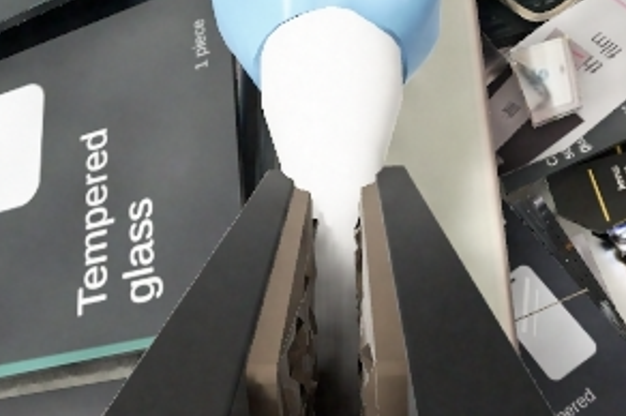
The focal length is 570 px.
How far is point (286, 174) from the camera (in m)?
0.074
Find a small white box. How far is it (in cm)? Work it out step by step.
Pixel: (554, 88)
Edge pixels: (521, 90), (576, 71)
Apparent span = √((576 - 521)² + (90 - 71)²) = 58 px
Actual span ≈ 4.2 cm
Distance = focal length · actual span / apparent span = 570 · 4.2 / 58 = 41.3 cm
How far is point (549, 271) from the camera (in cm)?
40.5
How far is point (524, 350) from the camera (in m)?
0.391
